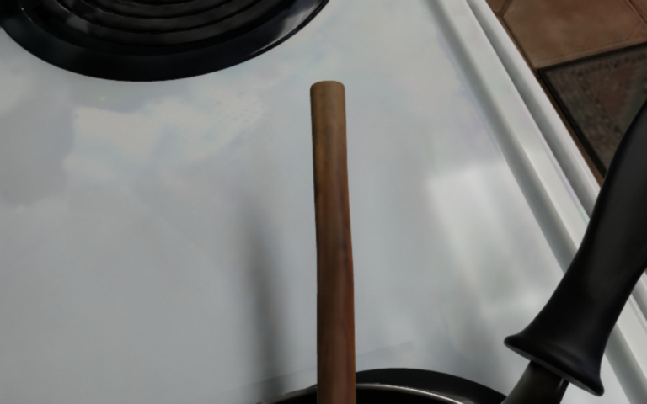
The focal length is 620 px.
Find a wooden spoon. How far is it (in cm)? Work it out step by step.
Location: (332, 279)
Opposite edges: (316, 242), (351, 242)
Apparent span = 351 - 316 = 35 px
Physical span ≈ 1.3 cm
Distance from the camera = focal length · physical span / apparent span = 620 · 1.3 / 35 = 23.0 cm
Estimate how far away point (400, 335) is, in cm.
28.7
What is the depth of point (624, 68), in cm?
152.8
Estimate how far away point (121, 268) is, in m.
0.306
